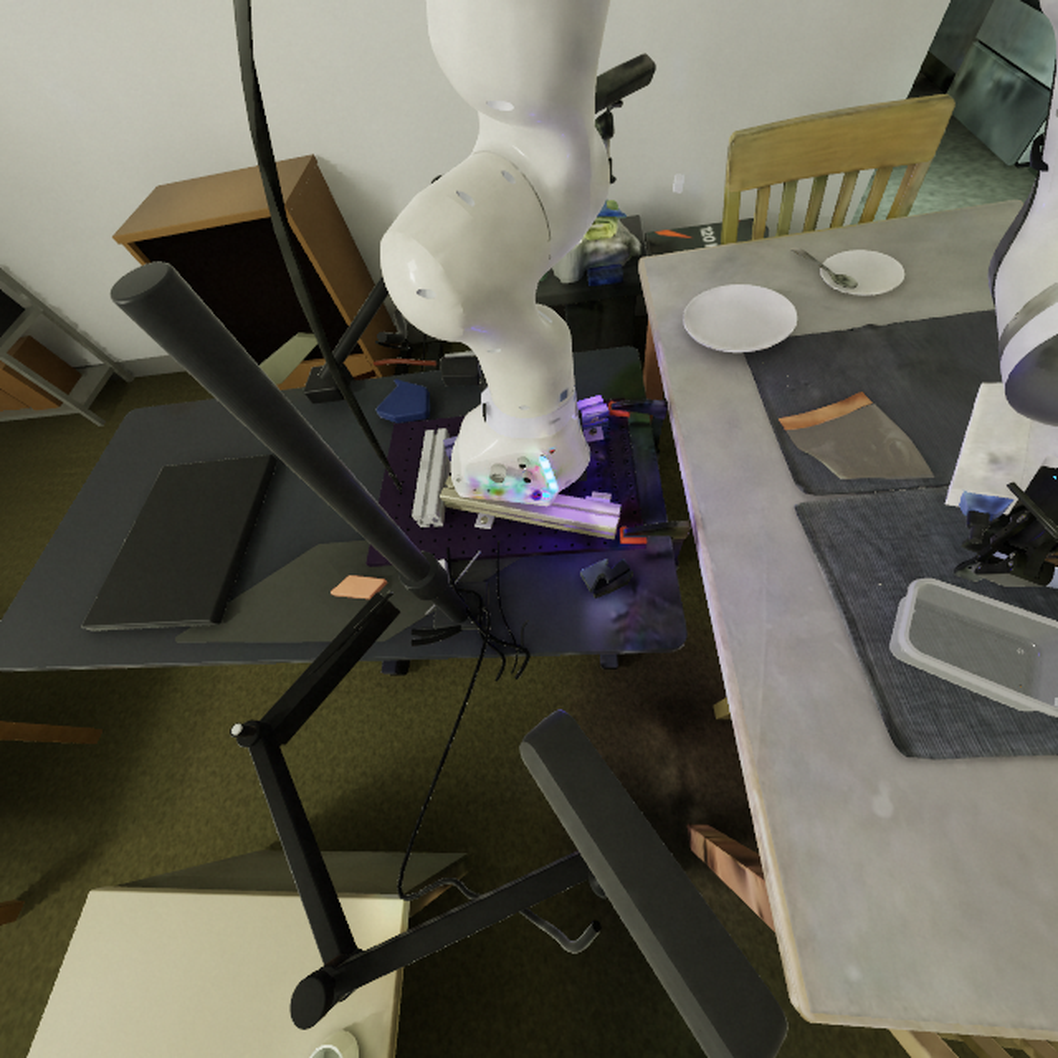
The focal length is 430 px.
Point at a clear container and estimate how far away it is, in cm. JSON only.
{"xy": [946, 635], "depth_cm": 51.6}
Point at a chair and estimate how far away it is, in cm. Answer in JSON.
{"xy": [799, 159], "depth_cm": 92.1}
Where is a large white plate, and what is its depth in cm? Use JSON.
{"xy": [746, 323], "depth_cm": 81.2}
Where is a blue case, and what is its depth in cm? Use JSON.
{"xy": [415, 400], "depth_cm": 86.2}
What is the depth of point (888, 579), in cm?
55.8
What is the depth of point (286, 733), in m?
0.44
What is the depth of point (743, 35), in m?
1.23
